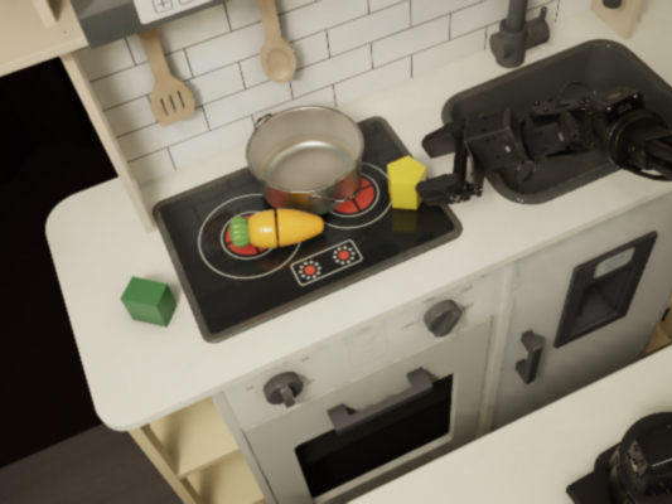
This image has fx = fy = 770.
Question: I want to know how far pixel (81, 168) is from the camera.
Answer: 163.8 cm

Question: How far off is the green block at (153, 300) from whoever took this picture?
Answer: 70.7 cm

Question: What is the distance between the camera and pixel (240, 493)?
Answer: 99.5 cm

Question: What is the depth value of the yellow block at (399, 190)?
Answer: 76.5 cm

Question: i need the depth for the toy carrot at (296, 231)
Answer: 74.9 cm

